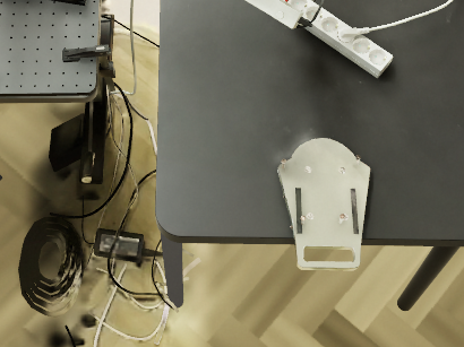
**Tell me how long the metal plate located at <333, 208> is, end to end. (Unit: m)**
0.28 m.

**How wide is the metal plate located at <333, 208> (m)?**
0.16 m.

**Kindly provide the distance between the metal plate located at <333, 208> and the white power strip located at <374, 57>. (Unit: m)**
0.36 m.

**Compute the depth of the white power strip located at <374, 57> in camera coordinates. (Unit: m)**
2.05 m.

